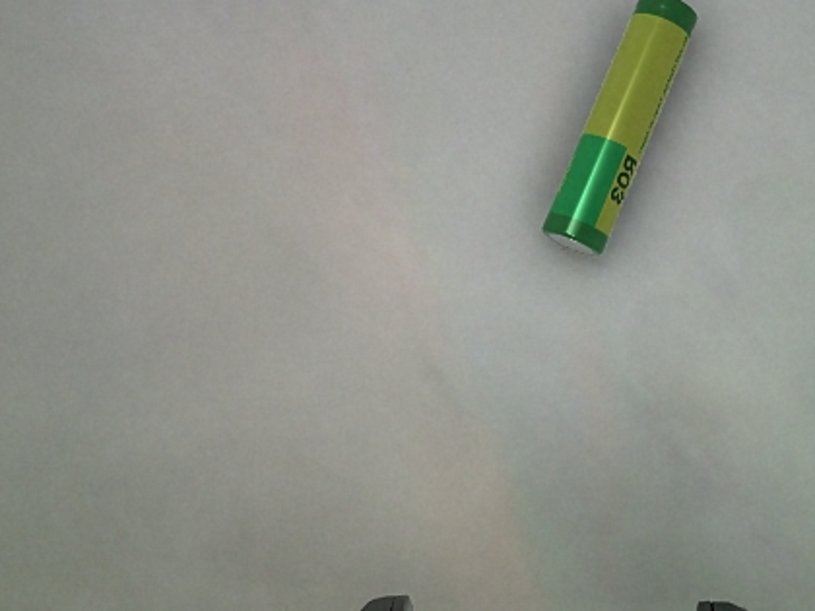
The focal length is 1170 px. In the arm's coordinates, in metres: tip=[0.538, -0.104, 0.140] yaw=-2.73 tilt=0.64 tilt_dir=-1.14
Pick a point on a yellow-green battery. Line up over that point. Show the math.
Yellow-green battery: at (621, 123)
Going straight down, the gripper lands at: (566, 586)
Offset right in the image ≈ 0.008 m
Offset up in the image ≈ 0.068 m
Image right, in the arm's axes = (cos(yaw), sin(yaw)) = (cos(-2.73), sin(-2.73)) = (-0.916, -0.400)
Image up, in the arm's axes = (-sin(yaw), cos(yaw)) = (0.400, -0.916)
Move = offset right × image right + offset up × image up = 0.008 × (-0.916, -0.400) + 0.068 × (0.400, -0.916) = (0.020, -0.065) m
Goal = tip + move = (0.538, -0.104) + (0.020, -0.065) = (0.558, -0.169) m
Distance to move = √(0.020² + (-0.065)²) = 0.068 m
Already lined up (within 0.02 m)? 0.068 ≥ 0.02, so no
